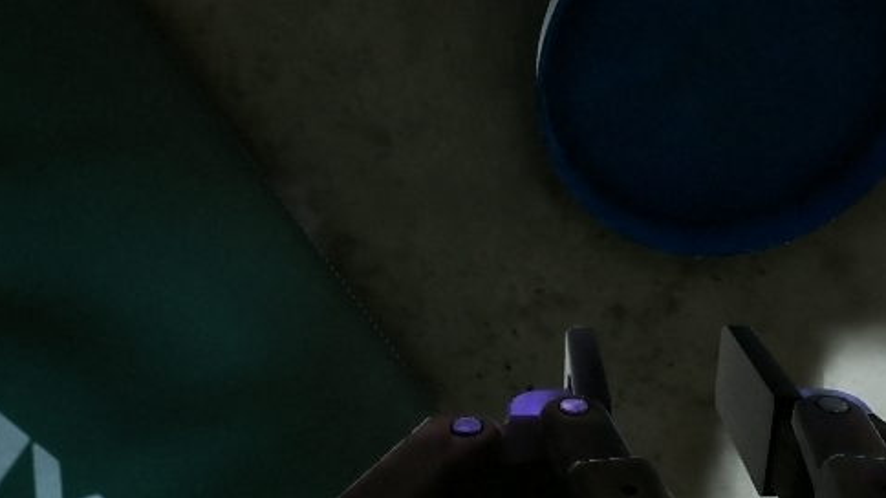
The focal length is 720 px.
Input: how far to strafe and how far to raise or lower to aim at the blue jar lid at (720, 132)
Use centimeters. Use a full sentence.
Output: To aim the arm at the blue jar lid, jog it 2.2 centimeters right and 4.8 centimeters up.
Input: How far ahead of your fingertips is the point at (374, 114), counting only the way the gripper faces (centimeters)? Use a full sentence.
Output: Along the tool axis, the point at (374, 114) sits beyond the tool tip by 4.4 centimeters.
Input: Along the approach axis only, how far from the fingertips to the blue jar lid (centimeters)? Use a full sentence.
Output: Depth-wise, along the approach, the blue jar lid lies in front of the fingers by 4.2 centimeters.
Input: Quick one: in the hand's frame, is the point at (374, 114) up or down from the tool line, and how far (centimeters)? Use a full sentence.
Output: Viewed through the wrist-mounted camera, the point at (374, 114) is displaced vertically from the gripper's boresight by 5.3 centimeters up.
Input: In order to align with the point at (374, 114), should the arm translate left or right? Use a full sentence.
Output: To line up with the point at (374, 114), the gripper must shift left.
